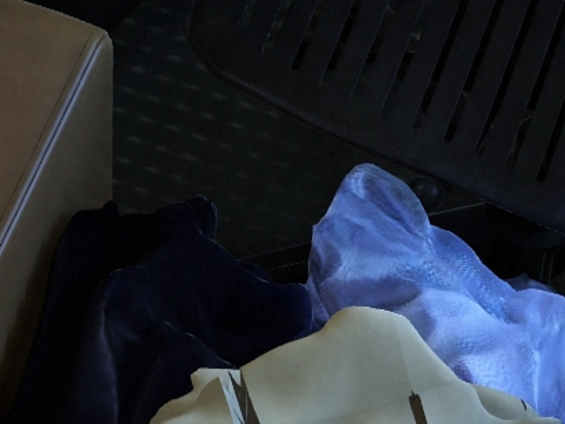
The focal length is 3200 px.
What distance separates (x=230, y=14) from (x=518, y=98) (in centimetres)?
23.4

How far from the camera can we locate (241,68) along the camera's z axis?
8.050 ft

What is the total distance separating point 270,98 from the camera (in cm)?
243.5

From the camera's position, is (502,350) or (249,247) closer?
(502,350)

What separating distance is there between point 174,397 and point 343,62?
432mm

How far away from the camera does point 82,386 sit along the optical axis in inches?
85.78

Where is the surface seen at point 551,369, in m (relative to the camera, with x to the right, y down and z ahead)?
(0.193, 0.113, 2.294)

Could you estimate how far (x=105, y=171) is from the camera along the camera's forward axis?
2337 mm

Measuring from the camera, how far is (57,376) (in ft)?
7.19

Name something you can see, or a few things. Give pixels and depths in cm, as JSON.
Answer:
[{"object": "black office chair", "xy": [529, 198], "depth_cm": 240.0}]

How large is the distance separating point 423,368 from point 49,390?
268 mm

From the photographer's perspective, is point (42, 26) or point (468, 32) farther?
point (468, 32)

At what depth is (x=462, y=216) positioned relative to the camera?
2.79 m

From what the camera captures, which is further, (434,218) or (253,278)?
(434,218)

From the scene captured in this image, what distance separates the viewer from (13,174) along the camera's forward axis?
2135 millimetres

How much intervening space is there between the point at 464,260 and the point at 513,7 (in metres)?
0.31

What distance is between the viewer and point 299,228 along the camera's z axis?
295.8 cm

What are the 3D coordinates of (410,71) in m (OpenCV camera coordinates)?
(0.100, -0.109, 2.487)
